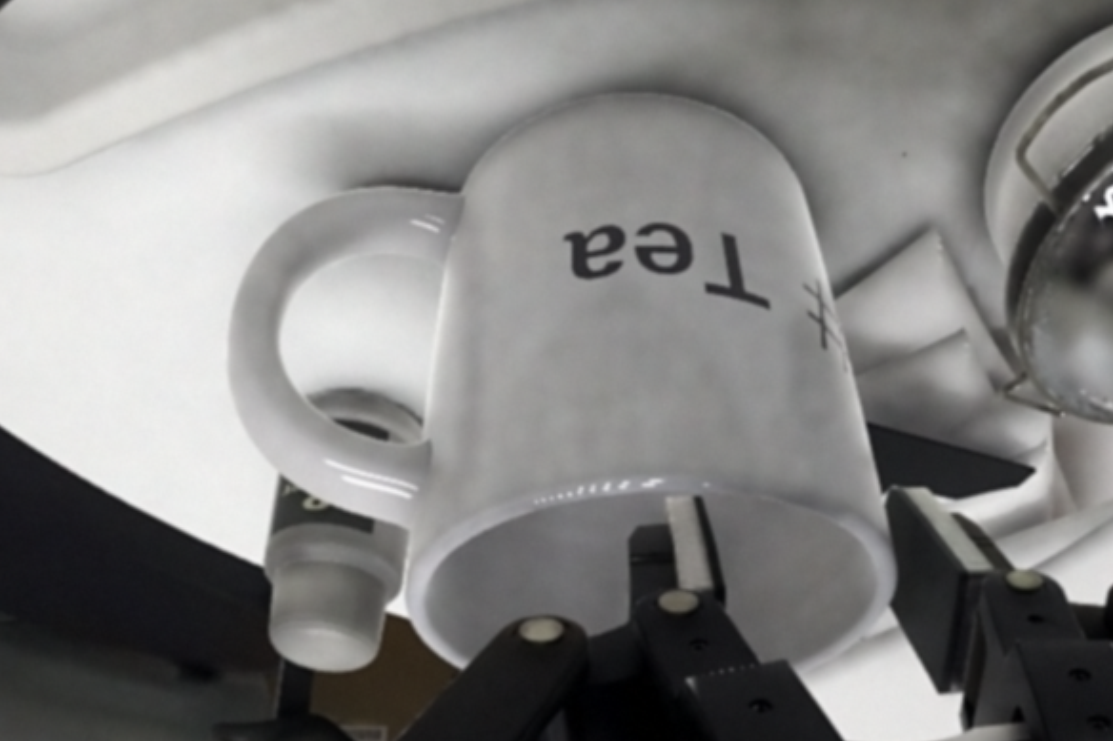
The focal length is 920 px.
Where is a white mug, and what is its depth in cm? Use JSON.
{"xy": [555, 391], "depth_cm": 13.1}
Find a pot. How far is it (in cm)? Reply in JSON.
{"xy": [1104, 65], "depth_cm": 12.9}
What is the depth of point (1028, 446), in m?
0.223
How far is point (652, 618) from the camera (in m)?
0.119
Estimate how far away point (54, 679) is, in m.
0.876
